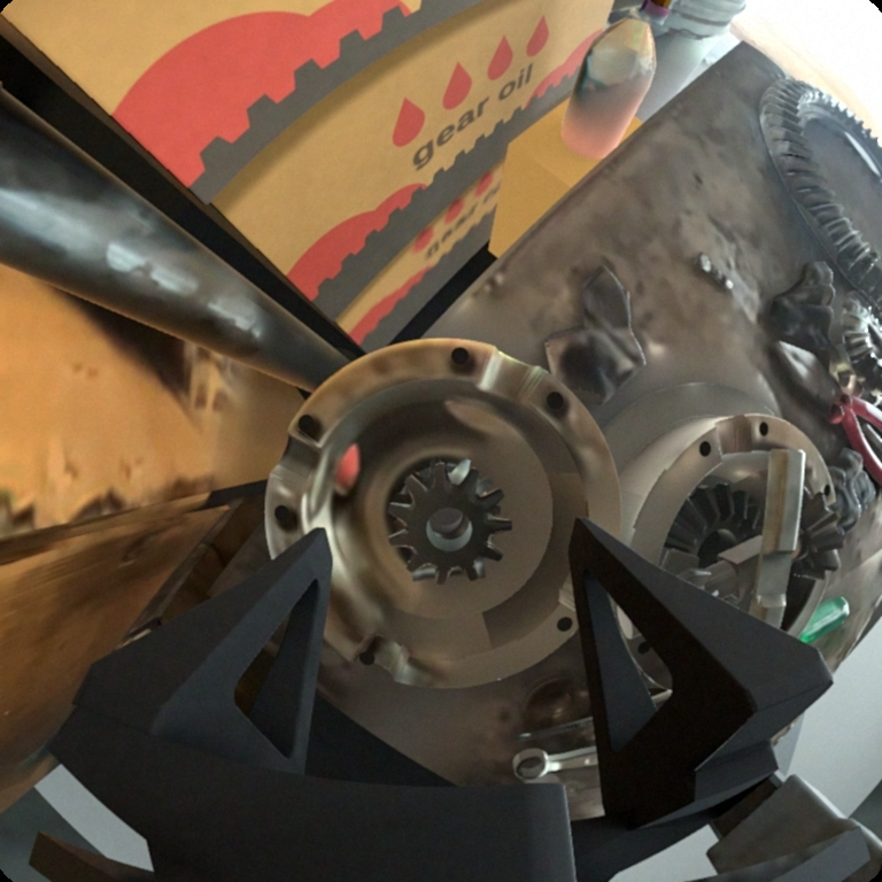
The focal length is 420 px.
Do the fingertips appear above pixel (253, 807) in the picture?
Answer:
Yes
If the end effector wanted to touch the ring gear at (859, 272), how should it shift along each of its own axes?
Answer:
Right: 380 mm / up: 100 mm / forward: 195 mm
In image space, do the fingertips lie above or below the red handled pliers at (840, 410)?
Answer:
Below
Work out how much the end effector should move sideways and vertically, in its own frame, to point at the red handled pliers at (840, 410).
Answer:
Right: 319 mm / down: 14 mm
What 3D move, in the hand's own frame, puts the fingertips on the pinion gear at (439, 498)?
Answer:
Left: 4 mm / down: 38 mm / forward: 67 mm
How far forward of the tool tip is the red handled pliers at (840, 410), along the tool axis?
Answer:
Roughly 133 mm
